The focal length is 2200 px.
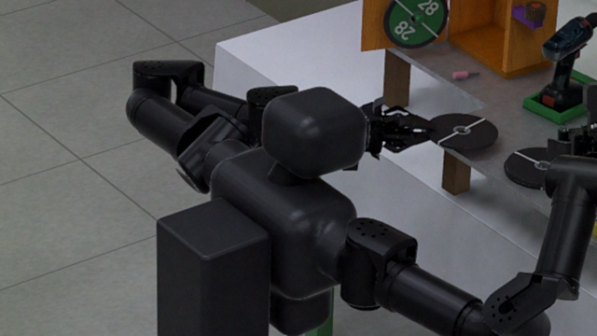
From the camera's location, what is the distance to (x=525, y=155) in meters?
4.141

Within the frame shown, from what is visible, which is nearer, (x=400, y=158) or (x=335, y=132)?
(x=335, y=132)

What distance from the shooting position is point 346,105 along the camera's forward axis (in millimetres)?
3787

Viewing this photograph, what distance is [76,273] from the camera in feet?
18.218

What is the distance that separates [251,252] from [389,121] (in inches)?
21.01

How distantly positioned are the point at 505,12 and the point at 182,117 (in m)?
0.837

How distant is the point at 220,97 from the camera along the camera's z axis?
165.97 inches

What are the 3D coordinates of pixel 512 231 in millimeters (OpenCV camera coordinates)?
(411, 123, 4216)

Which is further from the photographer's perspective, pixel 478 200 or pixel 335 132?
pixel 478 200

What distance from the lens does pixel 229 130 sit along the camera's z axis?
4.004m

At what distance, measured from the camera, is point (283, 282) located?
12.427 feet

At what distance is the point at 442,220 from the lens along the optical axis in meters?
4.352

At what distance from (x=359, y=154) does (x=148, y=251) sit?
6.323ft

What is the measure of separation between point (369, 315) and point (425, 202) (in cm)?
108.4

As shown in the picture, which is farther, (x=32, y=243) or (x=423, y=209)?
(x=32, y=243)

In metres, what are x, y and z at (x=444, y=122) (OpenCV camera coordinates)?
(0.280, -0.087, 4.214)

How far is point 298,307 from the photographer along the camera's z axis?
152.07 inches

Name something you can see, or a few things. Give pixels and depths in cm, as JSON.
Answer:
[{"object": "brown cylinder", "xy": [531, 9], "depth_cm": 428.6}, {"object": "green tray", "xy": [533, 105], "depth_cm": 430.6}, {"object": "black disc", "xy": [448, 126], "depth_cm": 420.2}, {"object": "drill", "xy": [559, 90], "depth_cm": 428.4}]
